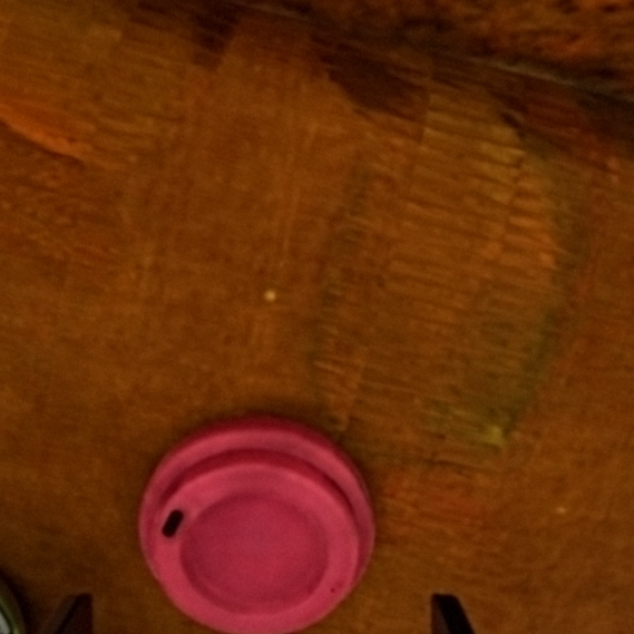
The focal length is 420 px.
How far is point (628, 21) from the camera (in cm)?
13.6
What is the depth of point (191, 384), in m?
0.170
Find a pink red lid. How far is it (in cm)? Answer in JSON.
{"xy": [262, 534], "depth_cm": 16.3}
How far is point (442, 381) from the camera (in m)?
0.169
